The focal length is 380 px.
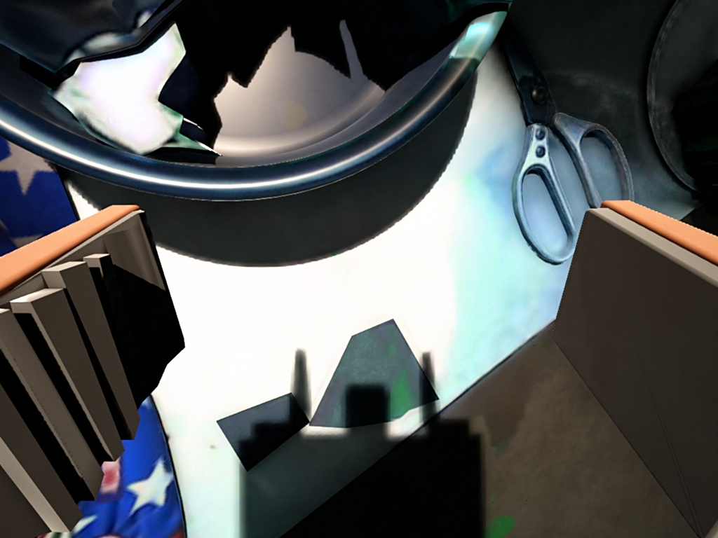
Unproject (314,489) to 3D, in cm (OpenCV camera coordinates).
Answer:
(-3.2, 16.0, 27.3)

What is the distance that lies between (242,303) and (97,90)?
0.134m

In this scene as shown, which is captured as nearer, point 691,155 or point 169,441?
point 169,441

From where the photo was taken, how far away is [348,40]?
0.741 feet

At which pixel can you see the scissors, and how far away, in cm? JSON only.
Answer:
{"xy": [512, 47], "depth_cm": 24.5}

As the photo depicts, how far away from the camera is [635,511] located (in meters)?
0.342

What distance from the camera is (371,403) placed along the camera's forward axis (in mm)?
269

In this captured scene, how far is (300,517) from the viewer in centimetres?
27.5

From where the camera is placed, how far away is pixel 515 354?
288 mm

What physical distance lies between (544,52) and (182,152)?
9.55 inches

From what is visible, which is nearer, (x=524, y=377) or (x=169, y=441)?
(x=169, y=441)

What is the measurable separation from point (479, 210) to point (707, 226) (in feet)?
0.670

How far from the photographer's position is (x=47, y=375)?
0.038 meters

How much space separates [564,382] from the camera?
30.2 centimetres

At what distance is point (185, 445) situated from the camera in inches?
9.77

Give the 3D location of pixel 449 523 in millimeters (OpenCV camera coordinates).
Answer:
(73, 204, 300)

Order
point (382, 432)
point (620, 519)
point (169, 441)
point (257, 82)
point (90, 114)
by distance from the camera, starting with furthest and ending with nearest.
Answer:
point (620, 519), point (382, 432), point (169, 441), point (257, 82), point (90, 114)

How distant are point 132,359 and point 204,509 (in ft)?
0.871
